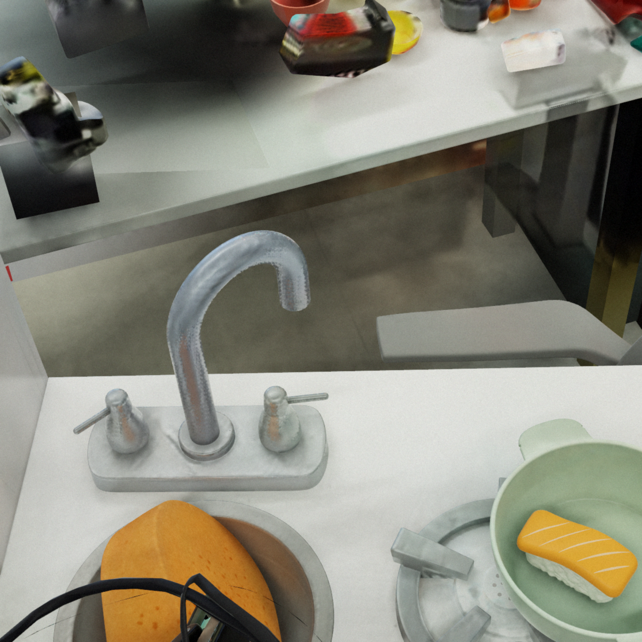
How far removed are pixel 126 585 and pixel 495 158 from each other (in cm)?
155.5

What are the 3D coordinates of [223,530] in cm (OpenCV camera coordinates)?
(-6.1, 13.3, 69.8)

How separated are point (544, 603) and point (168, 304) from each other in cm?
145.5

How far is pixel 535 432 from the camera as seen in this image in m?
0.632

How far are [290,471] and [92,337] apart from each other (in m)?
1.310

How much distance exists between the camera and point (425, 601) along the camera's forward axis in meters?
0.645

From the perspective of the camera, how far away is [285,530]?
687 millimetres

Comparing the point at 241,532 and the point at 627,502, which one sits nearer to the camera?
the point at 627,502

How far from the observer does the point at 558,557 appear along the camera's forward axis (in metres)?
0.592

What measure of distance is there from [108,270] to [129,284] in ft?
0.186

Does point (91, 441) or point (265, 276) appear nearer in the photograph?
point (91, 441)

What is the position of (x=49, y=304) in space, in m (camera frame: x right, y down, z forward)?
(-0.492, -0.030, 2.004)

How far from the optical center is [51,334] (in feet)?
6.427

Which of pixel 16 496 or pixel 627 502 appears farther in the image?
pixel 16 496

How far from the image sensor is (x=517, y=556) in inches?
24.64

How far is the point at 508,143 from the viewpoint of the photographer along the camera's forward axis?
1.901 metres

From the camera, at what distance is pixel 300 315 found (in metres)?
1.962
